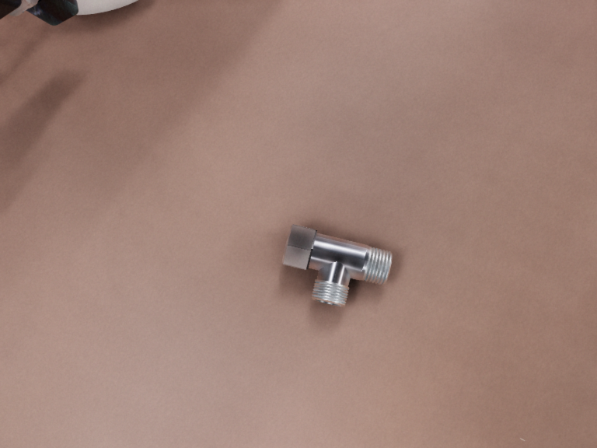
**Estimate depth: the silver metal fitting at (350, 256).
A: 0.17 m B: 0.05 m C: 0.31 m D: 0.10 m**
C

**If I'm looking through this camera, how far away is the surface at (435, 188)?
A: 0.18 m B: 0.35 m**
B

**How far away does the surface at (421, 278) sit from the point where this was shot?
A: 0.33 m B: 0.15 m**
A

**What depth would a depth sensor at the camera report for the surface at (298, 401)?
A: 0.32 m B: 0.15 m C: 0.66 m**
A

